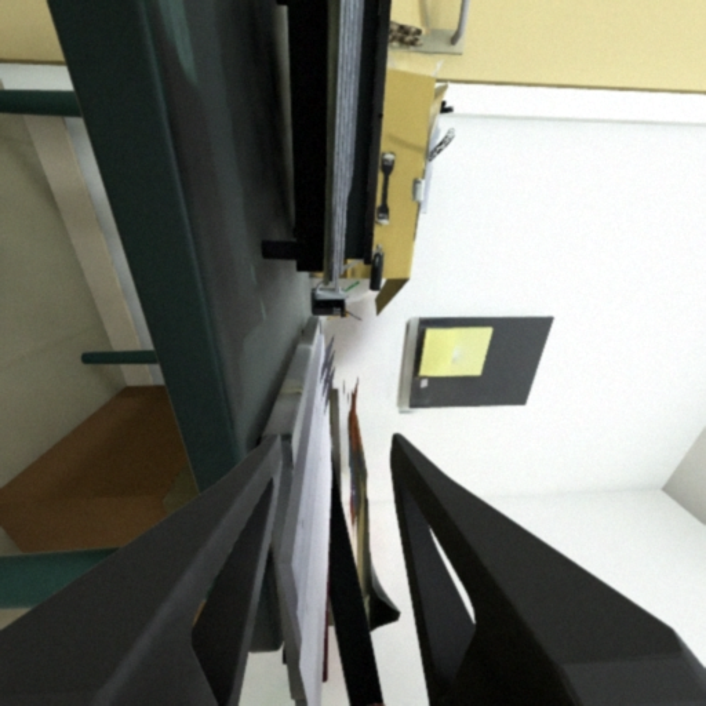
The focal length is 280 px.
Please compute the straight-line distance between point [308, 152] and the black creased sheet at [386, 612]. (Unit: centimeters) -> 86.9 centimeters
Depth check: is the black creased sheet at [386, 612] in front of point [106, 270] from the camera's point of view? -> yes
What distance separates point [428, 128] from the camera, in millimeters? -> 604 millimeters
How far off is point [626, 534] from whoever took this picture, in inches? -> 52.9 inches
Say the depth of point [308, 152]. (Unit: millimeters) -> 225 millimeters
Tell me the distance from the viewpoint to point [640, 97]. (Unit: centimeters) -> 77.2 centimeters
